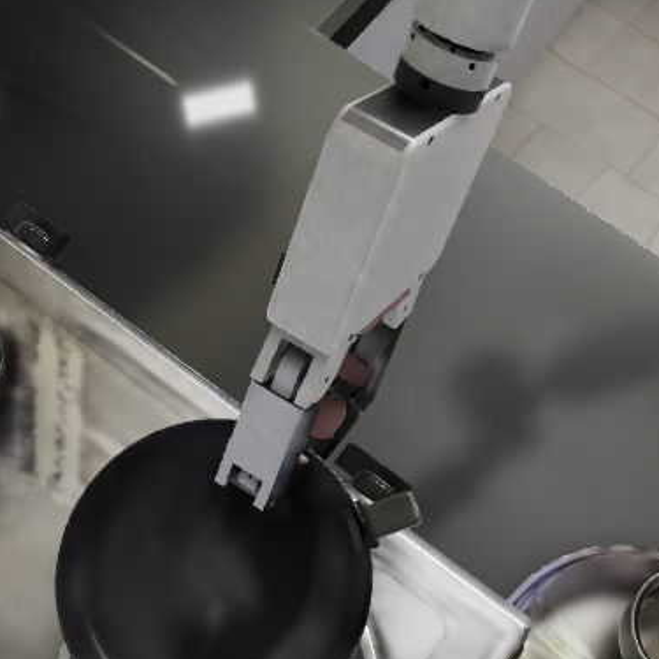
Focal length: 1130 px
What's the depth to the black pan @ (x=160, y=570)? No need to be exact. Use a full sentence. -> The distance from the camera to the black pan @ (x=160, y=570) is 72 centimeters.
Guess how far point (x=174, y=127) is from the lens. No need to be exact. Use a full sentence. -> The distance between the camera and point (x=174, y=127) comes out to 115 centimeters.
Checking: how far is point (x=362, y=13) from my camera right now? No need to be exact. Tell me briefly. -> The camera sees point (x=362, y=13) at a depth of 137 centimeters.
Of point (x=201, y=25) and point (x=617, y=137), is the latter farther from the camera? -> yes
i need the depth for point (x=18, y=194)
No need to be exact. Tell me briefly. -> The depth of point (x=18, y=194) is 111 centimeters.
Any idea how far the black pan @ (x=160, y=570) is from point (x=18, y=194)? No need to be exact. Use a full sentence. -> The vector from the black pan @ (x=160, y=570) to point (x=18, y=194) has a length of 52 centimeters.
